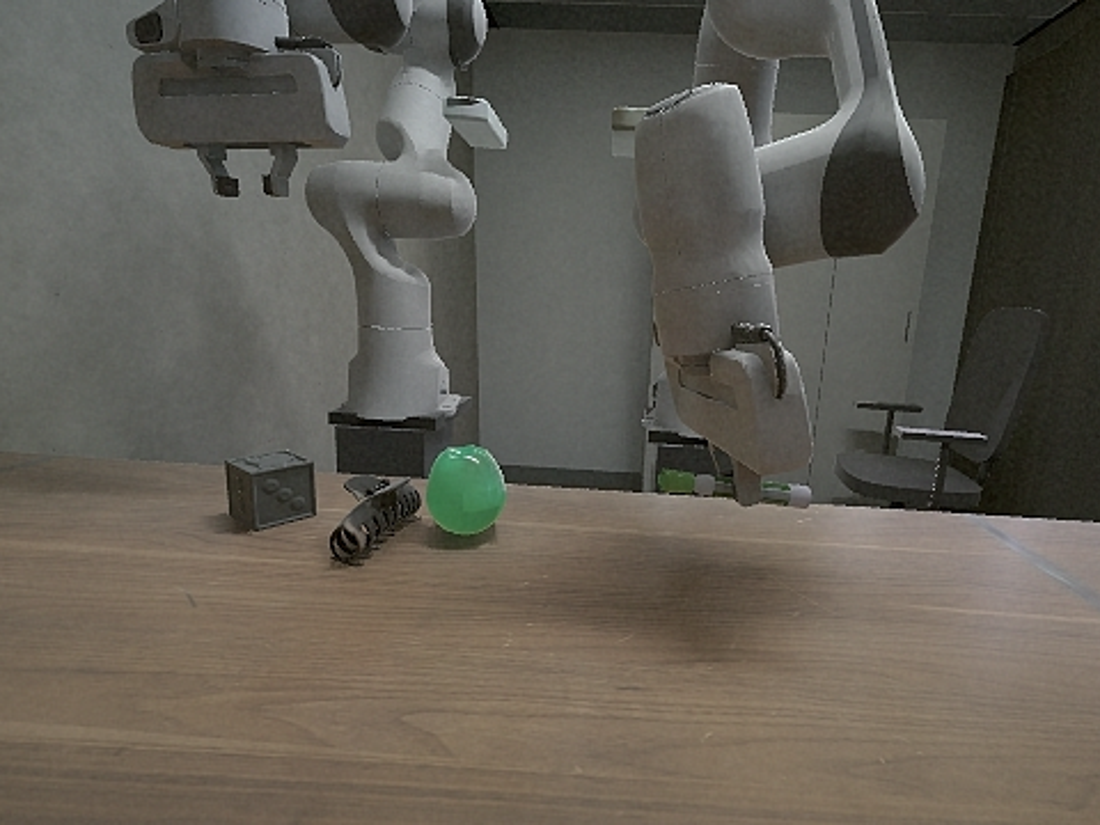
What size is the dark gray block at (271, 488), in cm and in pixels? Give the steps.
True span ≈ 6.8 cm
Edges: (265, 454), (278, 527)
Apparent span = √((278 − 265)² + (527 − 454)²) = 74 px
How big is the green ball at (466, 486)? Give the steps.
True span ≈ 7.5 cm
Edges: (466, 447), (466, 533)
Apparent span = 533 − 447 = 86 px
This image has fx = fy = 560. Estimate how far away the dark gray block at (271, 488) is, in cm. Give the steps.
Distance from the camera = focal length × true span ÷ apparent span = 560 × 6.8 ÷ 74 = 51.5 cm
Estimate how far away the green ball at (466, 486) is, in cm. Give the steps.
Distance from the camera = focal length × true span ÷ apparent span = 560 × 7.5 ÷ 86 = 48.8 cm
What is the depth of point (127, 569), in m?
0.412
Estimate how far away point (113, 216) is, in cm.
97.1
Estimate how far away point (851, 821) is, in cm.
23.8
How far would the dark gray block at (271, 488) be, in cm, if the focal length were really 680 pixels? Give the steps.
Distance from the camera = focal length × true span ÷ apparent span = 680 × 6.8 ÷ 74 = 62.5 cm
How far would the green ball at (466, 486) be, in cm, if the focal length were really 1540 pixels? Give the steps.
Distance from the camera = focal length × true span ÷ apparent span = 1540 × 7.5 ÷ 86 = 134.3 cm
